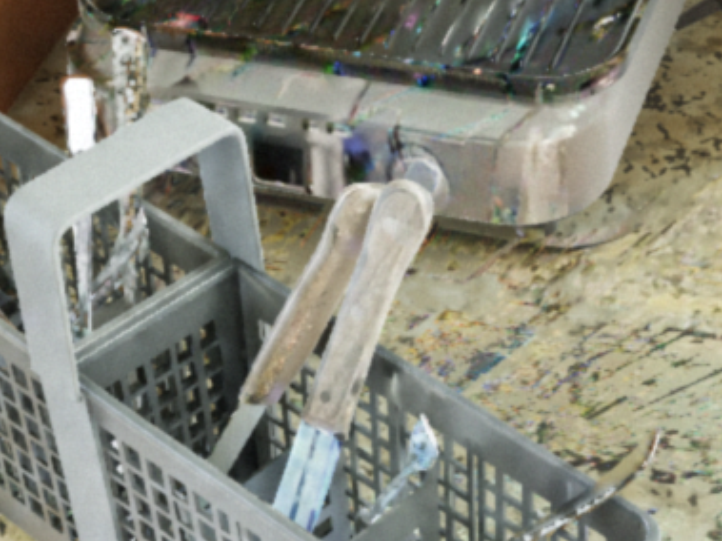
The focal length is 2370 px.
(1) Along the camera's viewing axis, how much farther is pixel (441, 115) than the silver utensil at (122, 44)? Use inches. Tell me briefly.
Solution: It's 7.0 inches deeper.
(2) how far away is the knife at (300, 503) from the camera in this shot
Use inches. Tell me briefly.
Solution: Close to 37.9 inches.
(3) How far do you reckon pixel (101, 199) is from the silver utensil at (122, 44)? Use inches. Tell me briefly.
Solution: Best guess: 4.5 inches.
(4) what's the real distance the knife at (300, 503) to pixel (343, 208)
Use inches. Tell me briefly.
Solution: They're about 5.0 inches apart.
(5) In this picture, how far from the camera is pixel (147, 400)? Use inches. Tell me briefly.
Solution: It's 39.4 inches away.
